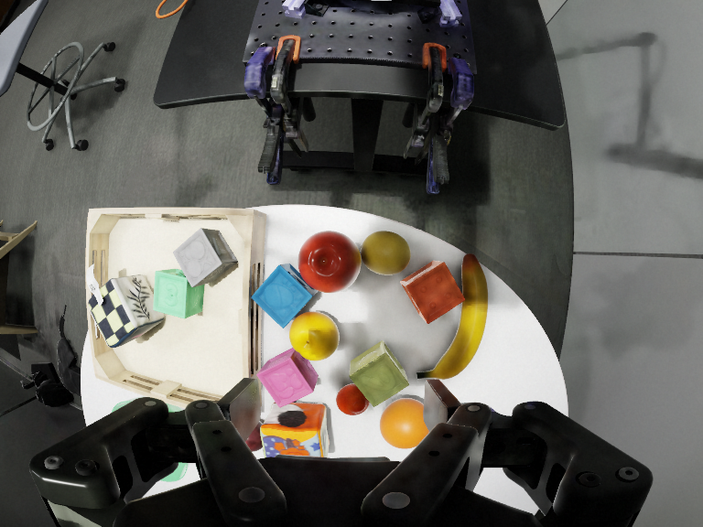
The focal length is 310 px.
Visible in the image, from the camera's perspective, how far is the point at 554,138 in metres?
1.09

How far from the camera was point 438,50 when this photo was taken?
303 mm

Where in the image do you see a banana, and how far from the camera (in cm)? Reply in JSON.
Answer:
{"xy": [470, 270], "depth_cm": 36.8}

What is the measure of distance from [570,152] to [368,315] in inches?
52.32

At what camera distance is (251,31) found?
0.32 m

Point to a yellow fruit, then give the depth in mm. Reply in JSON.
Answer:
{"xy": [314, 325], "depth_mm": 348}

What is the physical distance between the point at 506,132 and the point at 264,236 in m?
1.17

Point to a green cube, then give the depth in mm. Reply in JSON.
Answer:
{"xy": [170, 287], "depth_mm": 350}

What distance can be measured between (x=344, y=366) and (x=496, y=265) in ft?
3.09

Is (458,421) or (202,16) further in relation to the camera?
(202,16)

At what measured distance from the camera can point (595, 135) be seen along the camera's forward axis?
35.14 inches

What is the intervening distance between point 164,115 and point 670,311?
6.877 feet

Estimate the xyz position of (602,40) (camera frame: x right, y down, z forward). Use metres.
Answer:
(1.015, -0.901, 0.691)

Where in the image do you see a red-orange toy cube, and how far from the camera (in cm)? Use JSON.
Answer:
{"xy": [433, 300], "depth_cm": 34.8}

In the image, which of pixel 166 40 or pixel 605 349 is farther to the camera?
pixel 166 40

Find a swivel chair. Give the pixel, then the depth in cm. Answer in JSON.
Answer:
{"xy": [62, 87], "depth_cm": 90.6}

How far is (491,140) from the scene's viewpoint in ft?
3.61

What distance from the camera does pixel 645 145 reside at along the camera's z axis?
2.056 feet

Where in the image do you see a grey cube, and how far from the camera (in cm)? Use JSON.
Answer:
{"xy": [198, 260], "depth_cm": 34.7}

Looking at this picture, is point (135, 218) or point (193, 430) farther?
point (135, 218)

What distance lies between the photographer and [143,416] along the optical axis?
0.07m

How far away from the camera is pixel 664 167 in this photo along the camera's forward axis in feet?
1.84

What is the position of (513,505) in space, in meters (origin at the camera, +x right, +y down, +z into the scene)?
(0.323, 0.484, 0.413)
